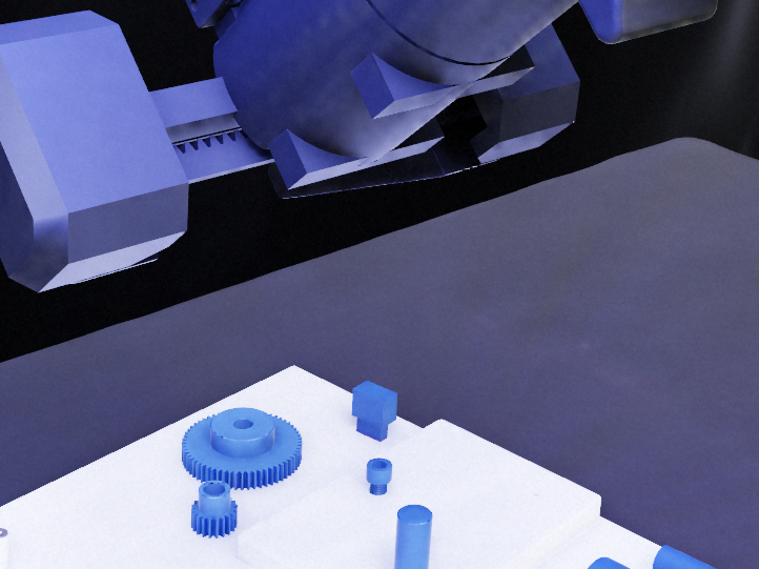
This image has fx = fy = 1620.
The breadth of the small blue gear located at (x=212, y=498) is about 2 centimeters.
